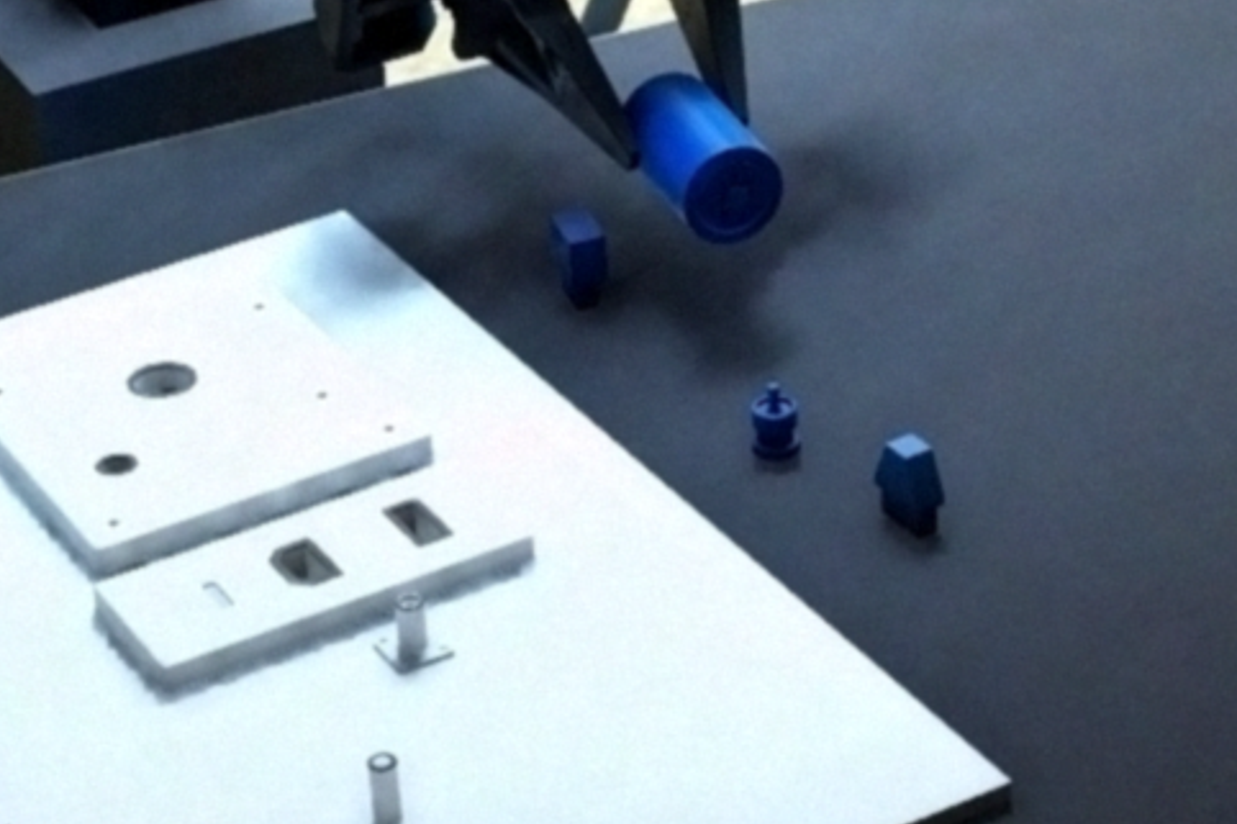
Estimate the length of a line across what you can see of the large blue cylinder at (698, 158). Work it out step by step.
Actual size: about 3.3 cm
Opposite edges: (659, 192), (740, 123)
Size in the image = sqrt((740 - 659)^2 + (192 - 123)^2) = 106 px
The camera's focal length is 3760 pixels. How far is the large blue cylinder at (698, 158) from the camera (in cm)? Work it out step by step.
Distance = focal length * actual size / size in the image = 3760 * 3.3 / 106 = 117.1 cm
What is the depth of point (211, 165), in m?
1.32
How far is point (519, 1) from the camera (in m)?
1.19
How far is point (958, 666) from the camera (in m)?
1.02
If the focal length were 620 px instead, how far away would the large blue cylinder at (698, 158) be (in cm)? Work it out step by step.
Distance = focal length * actual size / size in the image = 620 * 3.3 / 106 = 19.3 cm
